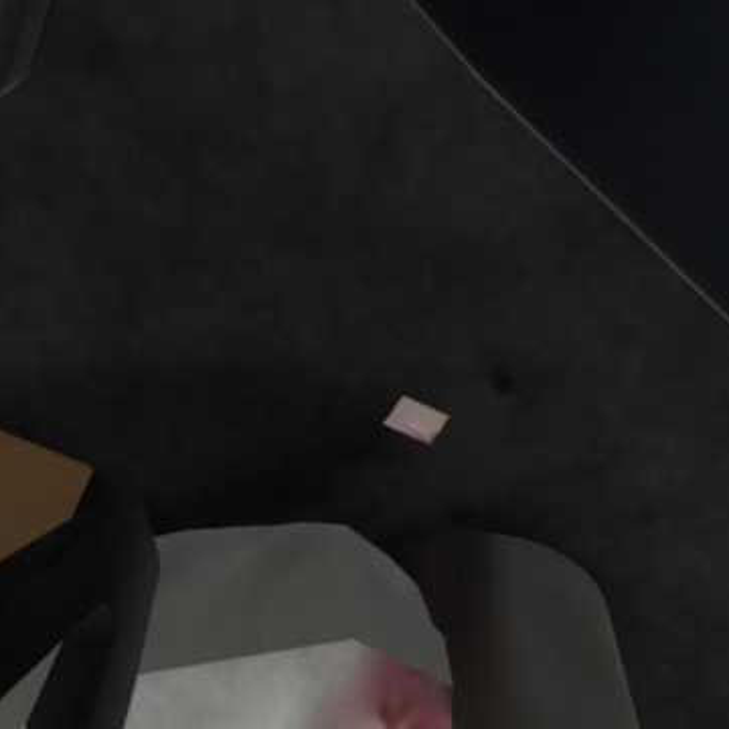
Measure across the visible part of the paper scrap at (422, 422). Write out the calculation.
True size ≈ 4.4 cm
Opposite edges: (393, 409), (439, 430)
Apparent size = √((439 - 393)² + (430 - 409)²) = 51 px
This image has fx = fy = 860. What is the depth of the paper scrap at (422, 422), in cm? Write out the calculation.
Distance from the camera = focal length × true size / apparent size = 860 × 4.4 / 51 = 74.2 cm
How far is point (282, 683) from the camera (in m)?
0.480
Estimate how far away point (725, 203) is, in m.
0.206
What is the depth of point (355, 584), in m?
0.545
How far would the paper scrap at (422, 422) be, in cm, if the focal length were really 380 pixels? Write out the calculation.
Distance from the camera = focal length × true size / apparent size = 380 × 4.4 / 51 = 32.8 cm
